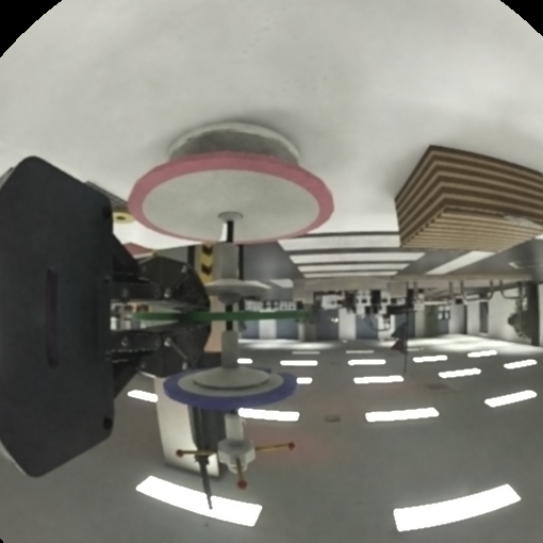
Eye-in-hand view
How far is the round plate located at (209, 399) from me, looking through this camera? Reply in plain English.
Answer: From the viewpoint of this photo, the round plate located at (209, 399) is 180 millimetres away.
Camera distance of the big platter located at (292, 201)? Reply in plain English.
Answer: From where the picture was taken, the big platter located at (292, 201) is about 238 millimetres away.
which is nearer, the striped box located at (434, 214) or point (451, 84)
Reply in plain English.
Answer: Checking the striped box located at (434, 214) against point (451, 84), the one with less depth is point (451, 84).
